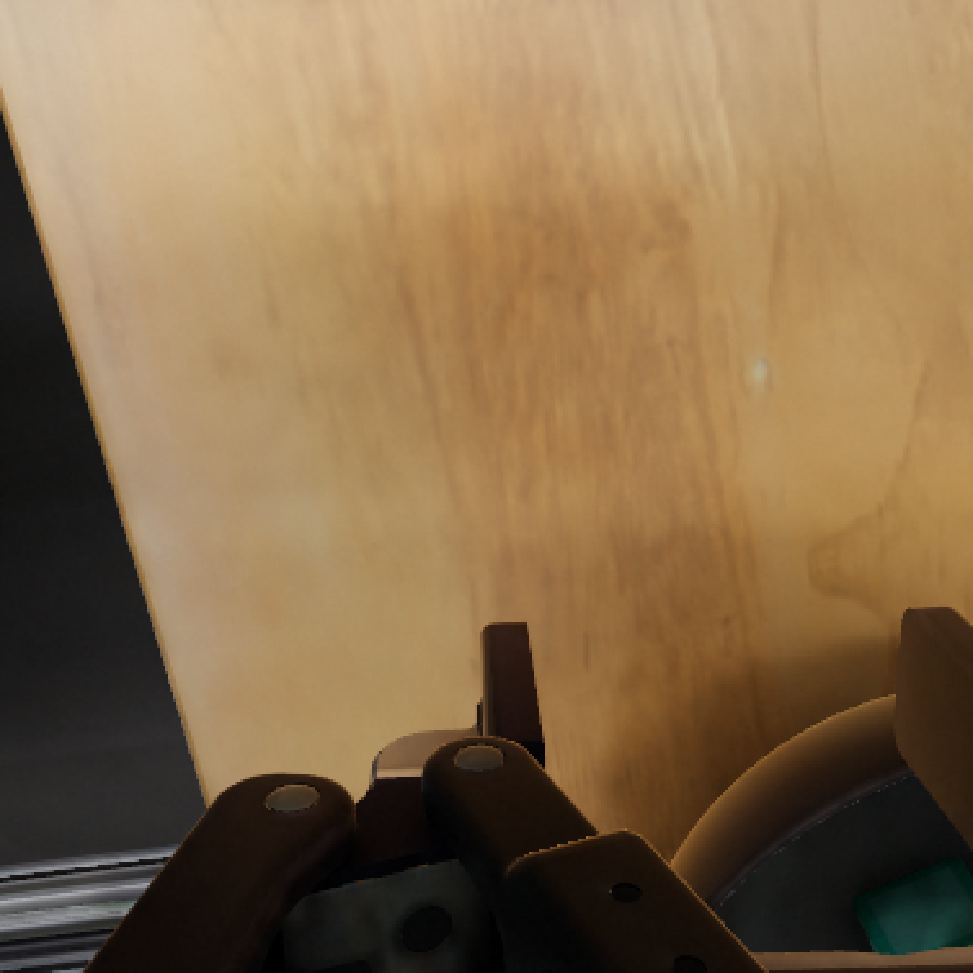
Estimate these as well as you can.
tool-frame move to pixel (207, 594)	left 93 millimeters, down 29 millimeters and forward 101 millimeters
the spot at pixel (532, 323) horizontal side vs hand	left
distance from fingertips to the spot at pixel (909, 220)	131 millimeters
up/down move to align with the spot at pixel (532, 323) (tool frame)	up 34 millimeters
